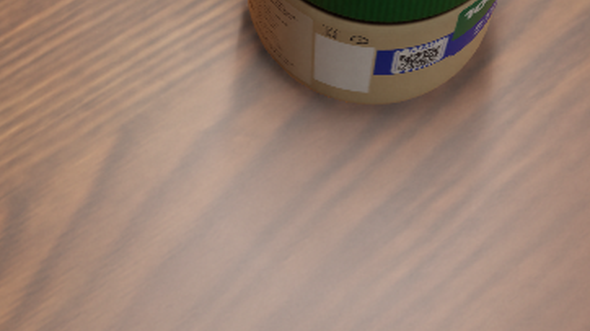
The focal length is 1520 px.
Q1. From this vantage point, how far off is point (x=144, y=260)?
A1. ~39.2 cm.

Q2. If you stretched a string from point (x=22, y=167) straight to point (x=48, y=147), how long would it be?
A2. ~0.8 cm.

Q3. From the camera, how far is point (x=400, y=203)?
A3. ~39.7 cm.

Q4. please estimate depth for point (x=475, y=323)
A4. ~38.7 cm.

Q5. At what distance from the camera does point (x=22, y=167) appear?
A5. ~39.9 cm.

Q6. How far is it from point (x=475, y=323) over to point (x=400, y=203)?
A6. ~3.7 cm.

Q7. Estimate the true distance between point (x=144, y=260) and point (x=246, y=108).
A7. ~4.9 cm.

